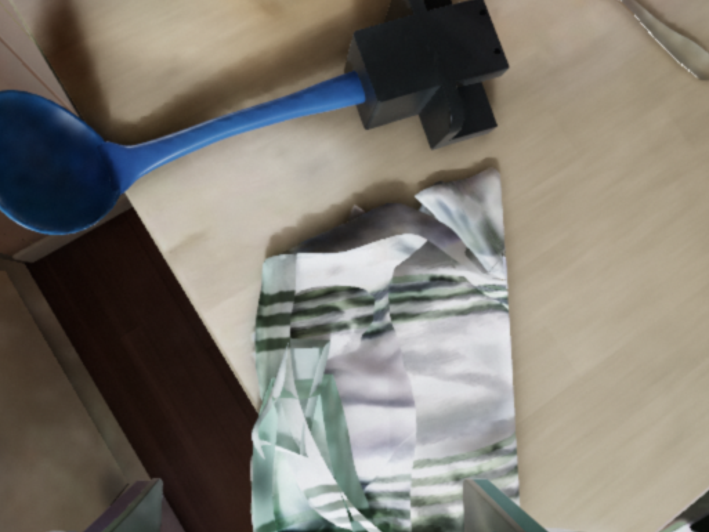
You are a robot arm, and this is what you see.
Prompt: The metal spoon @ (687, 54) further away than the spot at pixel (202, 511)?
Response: no

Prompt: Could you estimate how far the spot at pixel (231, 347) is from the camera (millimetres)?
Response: 274 millimetres

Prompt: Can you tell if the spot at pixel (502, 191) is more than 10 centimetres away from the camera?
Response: yes

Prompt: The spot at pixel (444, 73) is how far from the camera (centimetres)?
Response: 27.2 centimetres

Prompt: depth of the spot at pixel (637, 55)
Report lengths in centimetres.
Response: 35.6 centimetres

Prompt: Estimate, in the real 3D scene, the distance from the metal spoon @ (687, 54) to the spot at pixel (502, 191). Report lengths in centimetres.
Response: 18.3 centimetres

